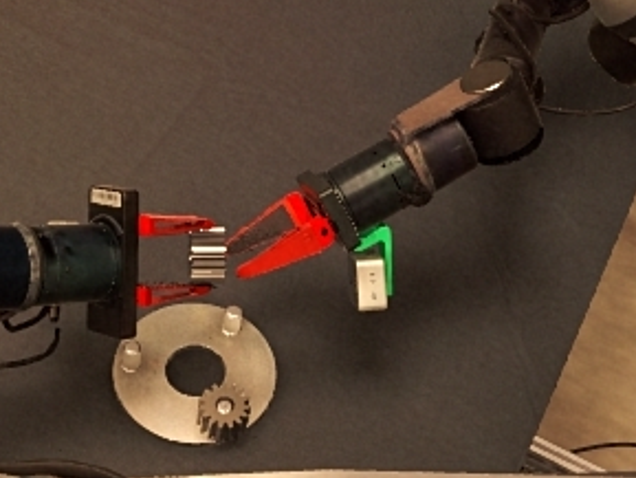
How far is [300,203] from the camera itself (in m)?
1.061

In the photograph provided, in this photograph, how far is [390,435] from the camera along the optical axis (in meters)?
1.104

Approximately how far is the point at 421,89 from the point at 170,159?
0.286 meters

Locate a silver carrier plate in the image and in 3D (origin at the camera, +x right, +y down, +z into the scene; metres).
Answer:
[148,384], at (-0.141, 0.120, 1.092)

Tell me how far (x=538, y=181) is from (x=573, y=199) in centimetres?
3.9

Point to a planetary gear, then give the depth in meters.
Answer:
(205, 243), 0.993 meters

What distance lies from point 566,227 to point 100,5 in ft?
1.774

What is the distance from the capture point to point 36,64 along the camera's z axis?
1.306 metres

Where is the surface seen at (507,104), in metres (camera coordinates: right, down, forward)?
(0.147, -0.104, 0.998)

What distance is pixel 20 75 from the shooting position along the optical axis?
4.246ft

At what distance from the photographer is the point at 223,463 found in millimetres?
1067

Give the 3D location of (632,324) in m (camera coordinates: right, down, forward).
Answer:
(0.572, 0.156, 2.349)

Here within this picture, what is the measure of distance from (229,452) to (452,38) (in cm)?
57.0

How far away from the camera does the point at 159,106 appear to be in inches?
51.00

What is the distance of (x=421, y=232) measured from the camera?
1.244 meters

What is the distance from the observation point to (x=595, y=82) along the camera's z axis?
1.409 m
